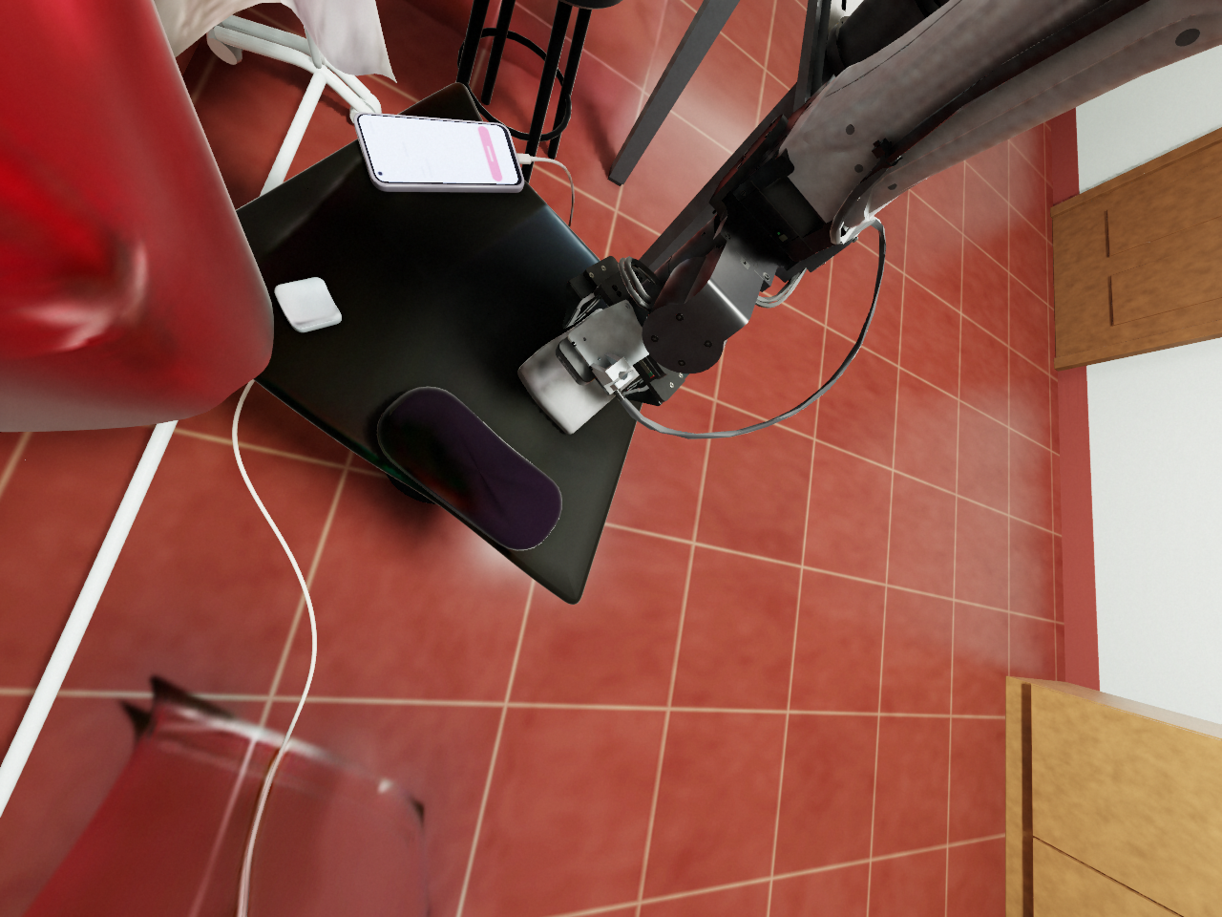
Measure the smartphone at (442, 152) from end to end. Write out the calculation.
Physical size ≈ 16.2 cm
Opposite edges: (361, 151), (516, 153)
Size in pixels = √((516 - 361)² + (153 - 151)²) = 155 px
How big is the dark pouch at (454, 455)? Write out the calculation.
Physical size ≈ 19.2 cm
Opposite edges: (393, 403), (547, 536)
Size in pixels = √((547 - 393)² + (536 - 403)²) = 203 px
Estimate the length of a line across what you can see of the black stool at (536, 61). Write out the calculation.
Physical size ≈ 21.5 cm
Opposite edges: (466, 32), (575, 78)
Size in pixels = √((575 - 466)² + (78 - 32)²) = 118 px
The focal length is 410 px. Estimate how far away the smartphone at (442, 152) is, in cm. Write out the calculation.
Depth = focal length × physical size / size in pixels = 410 × 16.2 / 155 = 42.9 cm
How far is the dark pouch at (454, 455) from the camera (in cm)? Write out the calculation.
Depth = focal length × physical size / size in pixels = 410 × 19.2 / 203 = 38.8 cm
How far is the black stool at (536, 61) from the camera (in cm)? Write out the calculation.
Depth = focal length × physical size / size in pixels = 410 × 21.5 / 118 = 74.7 cm
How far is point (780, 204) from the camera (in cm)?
25.4
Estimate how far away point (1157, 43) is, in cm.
11.5
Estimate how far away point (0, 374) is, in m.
0.191
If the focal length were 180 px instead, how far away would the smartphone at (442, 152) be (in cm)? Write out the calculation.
Depth = focal length × physical size / size in pixels = 180 × 16.2 / 155 = 18.8 cm
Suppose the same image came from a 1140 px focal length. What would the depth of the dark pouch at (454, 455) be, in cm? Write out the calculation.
Depth = focal length × physical size / size in pixels = 1140 × 19.2 / 203 = 107.8 cm
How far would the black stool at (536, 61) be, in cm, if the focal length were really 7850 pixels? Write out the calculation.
Depth = focal length × physical size / size in pixels = 7850 × 21.5 / 118 = 1430.3 cm
